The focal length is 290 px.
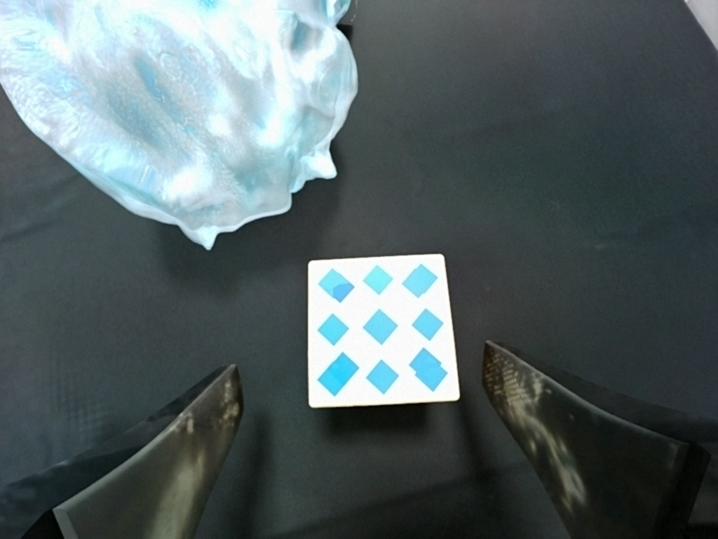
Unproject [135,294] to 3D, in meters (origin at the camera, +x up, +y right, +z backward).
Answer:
(-0.015, -0.134, -0.172)

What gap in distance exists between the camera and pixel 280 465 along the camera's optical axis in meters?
0.150

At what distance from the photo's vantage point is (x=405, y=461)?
0.150 meters

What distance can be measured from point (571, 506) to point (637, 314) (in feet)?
0.470

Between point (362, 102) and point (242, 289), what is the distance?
15.1cm

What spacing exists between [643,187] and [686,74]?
0.100 metres

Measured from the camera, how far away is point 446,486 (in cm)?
14.7

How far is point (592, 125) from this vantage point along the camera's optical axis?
0.635 feet

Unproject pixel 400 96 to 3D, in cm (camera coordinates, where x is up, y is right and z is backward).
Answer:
(12.1, 2.9, -20.1)

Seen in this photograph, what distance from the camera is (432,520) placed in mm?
144

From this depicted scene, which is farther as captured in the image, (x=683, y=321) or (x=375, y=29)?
(x=375, y=29)

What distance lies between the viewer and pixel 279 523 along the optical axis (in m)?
0.145

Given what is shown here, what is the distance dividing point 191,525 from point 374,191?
171 mm

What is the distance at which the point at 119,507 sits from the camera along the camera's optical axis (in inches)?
2.17

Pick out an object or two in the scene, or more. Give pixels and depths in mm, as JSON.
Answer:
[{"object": "puzzle cube", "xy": [383, 361], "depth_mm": 107}]

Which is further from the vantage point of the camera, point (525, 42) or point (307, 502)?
point (525, 42)

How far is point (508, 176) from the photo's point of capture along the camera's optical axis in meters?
0.186

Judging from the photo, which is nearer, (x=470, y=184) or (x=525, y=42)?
(x=470, y=184)
